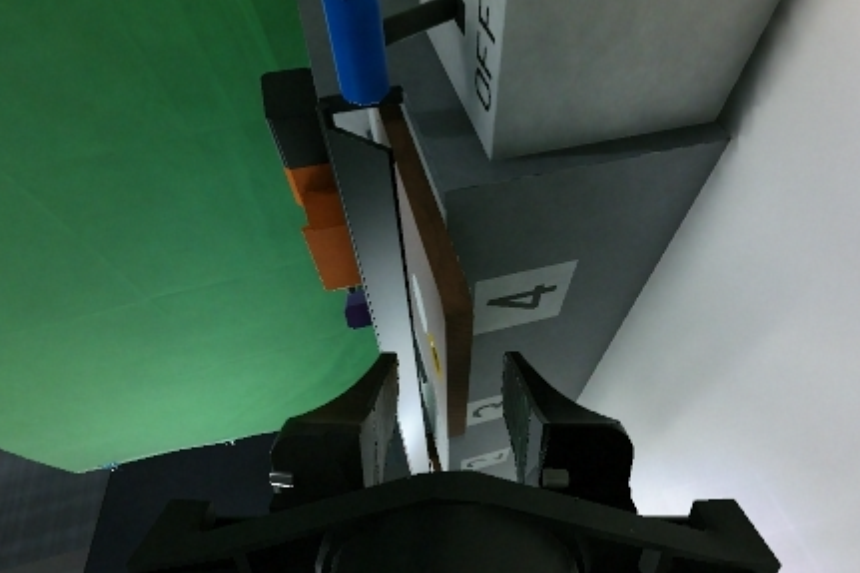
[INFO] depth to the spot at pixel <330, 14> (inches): 5.2
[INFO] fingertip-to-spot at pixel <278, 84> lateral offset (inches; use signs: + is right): -3.3
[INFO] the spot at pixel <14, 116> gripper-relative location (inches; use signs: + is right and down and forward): [-13.8, -3.4, +9.9]
